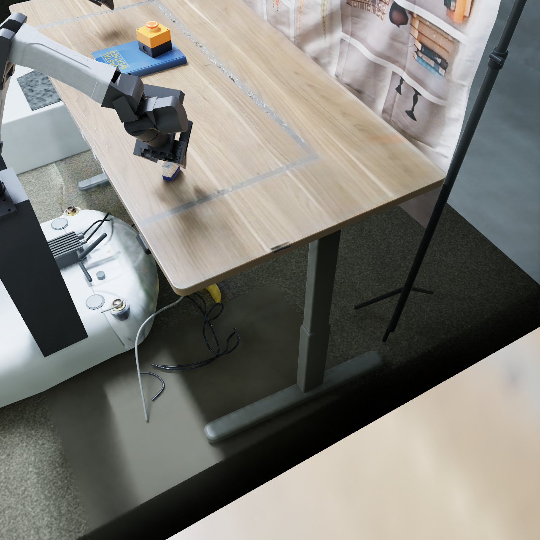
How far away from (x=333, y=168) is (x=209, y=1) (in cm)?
98.7

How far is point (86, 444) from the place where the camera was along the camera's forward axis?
1.84 metres

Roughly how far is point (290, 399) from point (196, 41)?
1208 mm

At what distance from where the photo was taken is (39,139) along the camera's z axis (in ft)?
8.70

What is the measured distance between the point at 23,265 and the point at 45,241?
0.283 ft

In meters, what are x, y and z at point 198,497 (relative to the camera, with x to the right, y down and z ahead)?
(-0.218, 0.691, 1.735)

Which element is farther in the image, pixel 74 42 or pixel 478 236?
pixel 478 236

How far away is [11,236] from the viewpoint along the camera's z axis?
54.60 inches

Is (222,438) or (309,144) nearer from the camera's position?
(309,144)

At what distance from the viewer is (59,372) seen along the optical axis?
74.25 inches

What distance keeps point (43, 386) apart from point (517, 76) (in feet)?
6.40

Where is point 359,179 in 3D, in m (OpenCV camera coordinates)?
(0.218, -0.221, 1.389)

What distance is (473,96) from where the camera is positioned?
7.307 feet

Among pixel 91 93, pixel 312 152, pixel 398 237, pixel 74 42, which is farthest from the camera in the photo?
pixel 398 237

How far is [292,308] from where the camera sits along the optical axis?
7.220 ft

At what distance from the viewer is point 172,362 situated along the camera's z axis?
2.04 m

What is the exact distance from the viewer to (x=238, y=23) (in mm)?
1904
